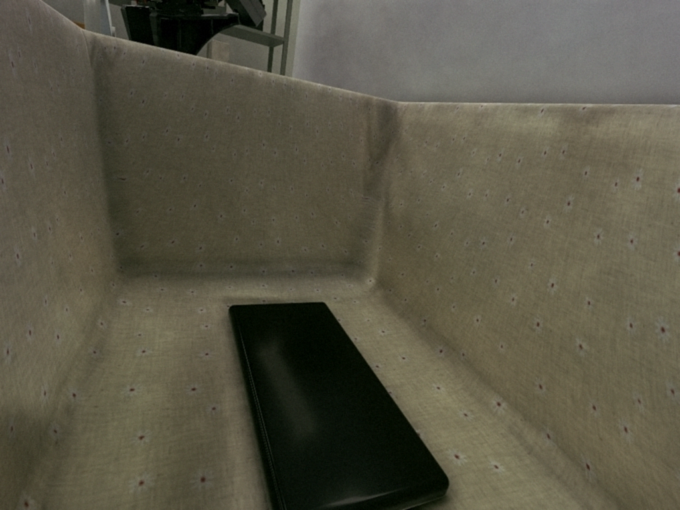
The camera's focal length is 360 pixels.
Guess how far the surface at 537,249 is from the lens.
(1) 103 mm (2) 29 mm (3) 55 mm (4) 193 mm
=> 4
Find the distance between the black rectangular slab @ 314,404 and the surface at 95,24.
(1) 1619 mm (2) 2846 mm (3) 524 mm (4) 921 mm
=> 4
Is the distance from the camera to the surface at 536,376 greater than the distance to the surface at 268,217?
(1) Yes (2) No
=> 2
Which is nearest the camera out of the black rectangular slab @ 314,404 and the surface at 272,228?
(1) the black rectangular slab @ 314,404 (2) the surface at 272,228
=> 1
